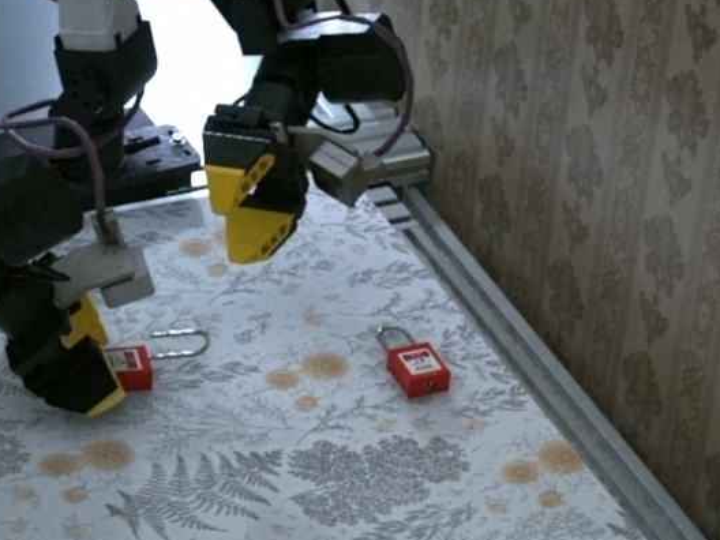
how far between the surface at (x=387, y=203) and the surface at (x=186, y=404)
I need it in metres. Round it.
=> 0.4 meters.
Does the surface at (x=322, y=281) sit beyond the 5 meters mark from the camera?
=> No.
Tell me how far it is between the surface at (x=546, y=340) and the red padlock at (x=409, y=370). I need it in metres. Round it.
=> 0.2 meters.
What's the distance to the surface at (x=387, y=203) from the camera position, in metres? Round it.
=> 2.6 meters.
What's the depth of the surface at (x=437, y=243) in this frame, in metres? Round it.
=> 2.6 meters.
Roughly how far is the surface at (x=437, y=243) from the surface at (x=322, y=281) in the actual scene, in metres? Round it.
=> 0.2 meters.
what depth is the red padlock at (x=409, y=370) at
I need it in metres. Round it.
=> 2.3 meters.
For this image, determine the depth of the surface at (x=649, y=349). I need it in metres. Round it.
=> 2.3 meters.
